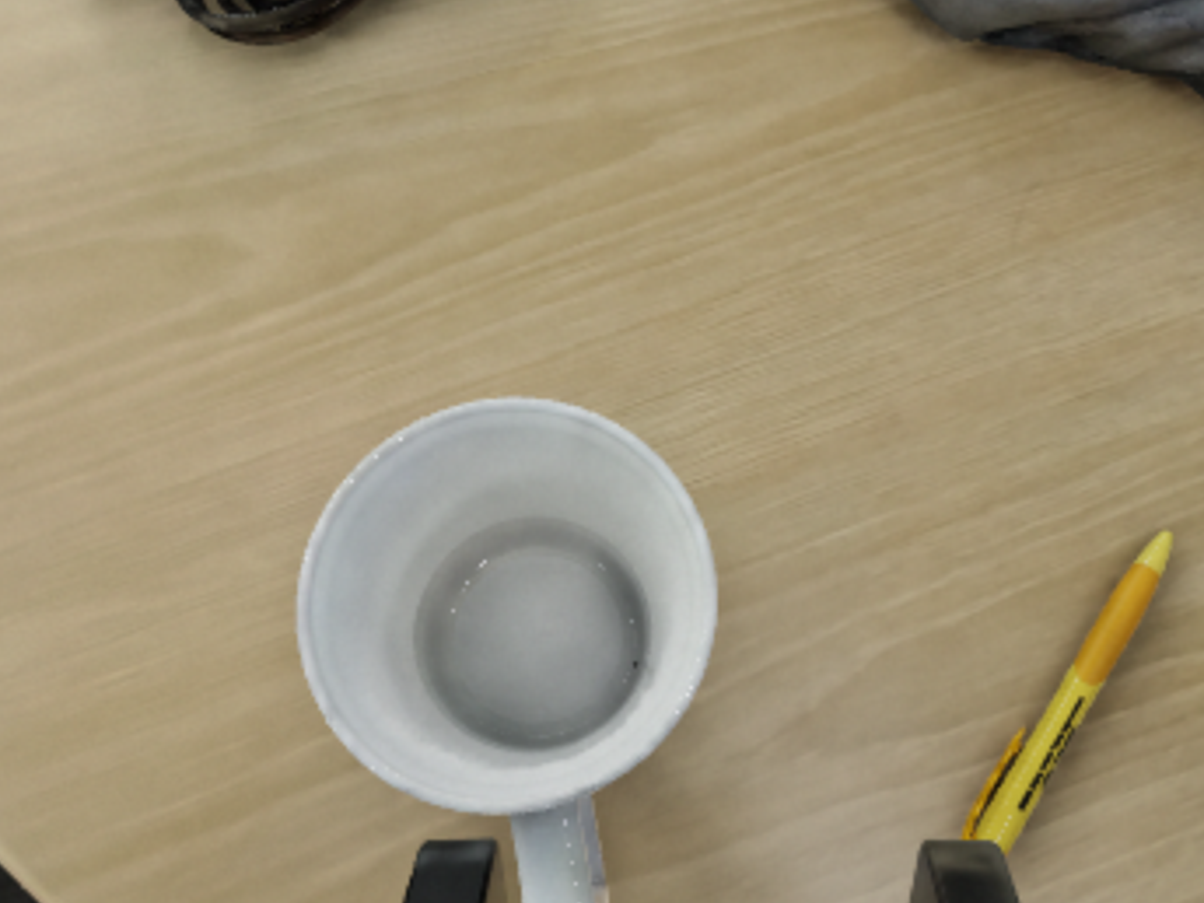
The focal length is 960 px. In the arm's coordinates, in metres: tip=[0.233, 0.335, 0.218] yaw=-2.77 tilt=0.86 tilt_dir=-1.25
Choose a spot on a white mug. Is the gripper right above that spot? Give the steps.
White mug: pixel (488, 589)
Going straight down, the gripper lands at: (652, 805)
Gap right in the picture: about -0.052 m
Gap up in the picture: about 0.063 m
Picture right, in the arm's axes = (cos(yaw), sin(yaw)) = (cos(-2.77), sin(-2.77)) = (-0.932, -0.363)
Picture up, in the arm's axes = (-sin(yaw), cos(yaw)) = (0.363, -0.932)
Move = gap right * picture right + gap up * picture up = -0.052 * (-0.932, -0.363) + 0.063 * (0.363, -0.932) = (0.071, -0.040) m
New position = tip + move = (0.233, 0.335) + (0.071, -0.040) = (0.304, 0.295) m
Length of the move = sqrt(0.071^2 + (-0.040)^2) = 0.081 m
Lined up (within 0.02 m)? 0.081 >= 0.02, so no
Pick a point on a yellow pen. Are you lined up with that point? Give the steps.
Yellow pen: pixel (1034, 761)
Going straight down, the gripper lands at: (652, 805)
Gap right in the picture: about 0.114 m
Gap up in the picture: about 0.012 m
Picture right, in the arm's axes = (cos(yaw), sin(yaw)) = (cos(-2.77), sin(-2.77)) = (-0.932, -0.363)
Picture up, in the arm's axes = (-sin(yaw), cos(yaw)) = (0.363, -0.932)
Move = gap right * picture right + gap up * picture up = 0.114 * (-0.932, -0.363) + 0.012 * (0.363, -0.932) = (-0.102, -0.053) m
New position = tip + move = (0.233, 0.335) + (-0.102, -0.053) = (0.131, 0.282) m
Length of the move = sqrt((-0.102)^2 + (-0.053)^2) = 0.115 m
Lined up (within 0.02 m)? 0.115 >= 0.02, so no
